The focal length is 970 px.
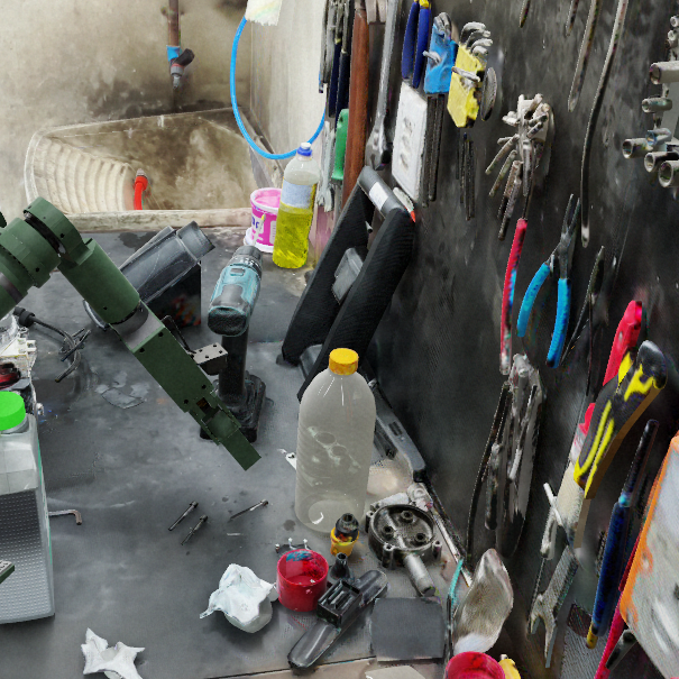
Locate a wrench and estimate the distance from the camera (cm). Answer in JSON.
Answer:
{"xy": [382, 150], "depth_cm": 121.0}

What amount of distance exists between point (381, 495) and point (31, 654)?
0.428m

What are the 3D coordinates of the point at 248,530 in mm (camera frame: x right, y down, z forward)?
(-101, 212, 1078)

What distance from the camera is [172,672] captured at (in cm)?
90.6

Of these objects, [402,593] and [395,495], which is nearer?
[402,593]

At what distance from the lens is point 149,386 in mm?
1300

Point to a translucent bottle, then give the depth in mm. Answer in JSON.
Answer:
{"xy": [335, 414], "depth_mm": 996}

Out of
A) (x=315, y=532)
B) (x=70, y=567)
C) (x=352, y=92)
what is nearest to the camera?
(x=70, y=567)

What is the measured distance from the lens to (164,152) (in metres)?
2.193

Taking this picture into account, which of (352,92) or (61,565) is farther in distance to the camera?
(352,92)

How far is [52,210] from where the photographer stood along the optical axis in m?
0.842

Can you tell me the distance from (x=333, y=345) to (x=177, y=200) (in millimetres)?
1160

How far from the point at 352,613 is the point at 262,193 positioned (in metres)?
0.910

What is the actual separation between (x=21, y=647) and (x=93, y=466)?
273mm

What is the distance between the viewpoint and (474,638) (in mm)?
939

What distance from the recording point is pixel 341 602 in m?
0.955

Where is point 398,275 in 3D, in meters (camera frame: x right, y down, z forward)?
(0.072, -0.077, 1.177)

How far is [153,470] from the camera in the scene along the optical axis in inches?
45.36

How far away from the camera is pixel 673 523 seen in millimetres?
611
